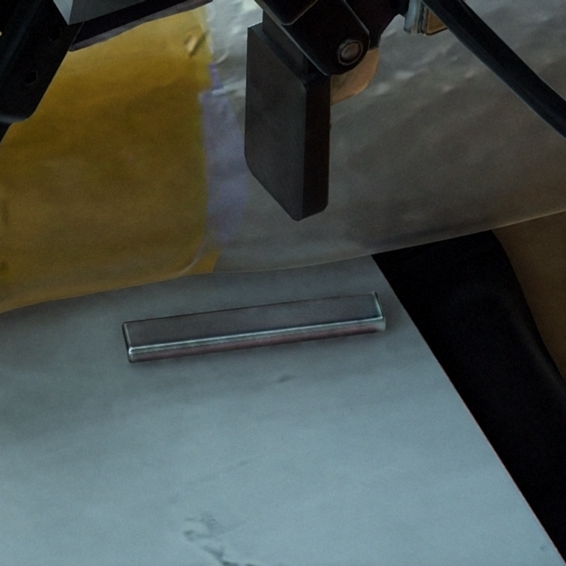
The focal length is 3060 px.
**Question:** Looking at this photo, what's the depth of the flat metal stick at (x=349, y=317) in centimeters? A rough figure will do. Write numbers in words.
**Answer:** sixty-nine centimetres

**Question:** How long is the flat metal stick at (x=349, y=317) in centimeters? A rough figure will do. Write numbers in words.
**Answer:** six centimetres

